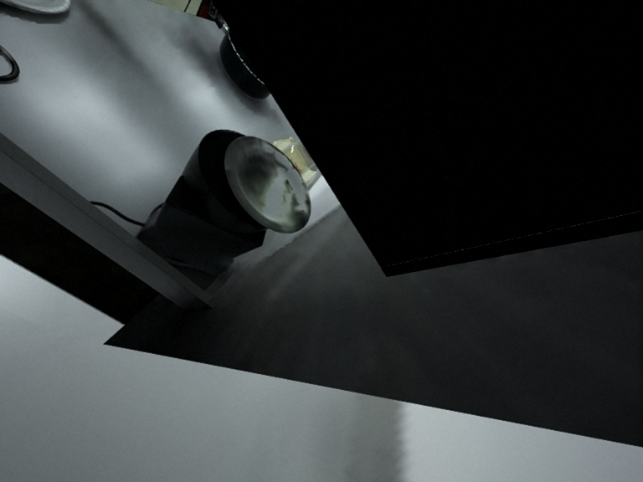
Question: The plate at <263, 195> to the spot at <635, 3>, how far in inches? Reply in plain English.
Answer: The Euclidean distance from the plate at <263, 195> to the spot at <635, 3> measures 13.0 inches.

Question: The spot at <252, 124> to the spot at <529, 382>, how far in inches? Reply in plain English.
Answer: The Euclidean distance from the spot at <252, 124> to the spot at <529, 382> measures 40.8 inches.

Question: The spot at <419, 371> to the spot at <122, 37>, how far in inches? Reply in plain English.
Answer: The Euclidean distance from the spot at <419, 371> to the spot at <122, 37> measures 38.6 inches.

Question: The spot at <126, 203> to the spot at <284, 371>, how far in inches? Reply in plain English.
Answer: The Euclidean distance from the spot at <126, 203> to the spot at <284, 371> measures 20.6 inches.

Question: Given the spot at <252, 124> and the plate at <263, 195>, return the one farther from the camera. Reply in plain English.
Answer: Looking at the spot at <252, 124> and the plate at <263, 195>, the one further back is the spot at <252, 124>.

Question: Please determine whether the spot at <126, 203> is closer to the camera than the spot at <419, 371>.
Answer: no

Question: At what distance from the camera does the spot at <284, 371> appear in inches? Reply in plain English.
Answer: Seen from the camera, the spot at <284, 371> lies at a depth of 6.9 inches.

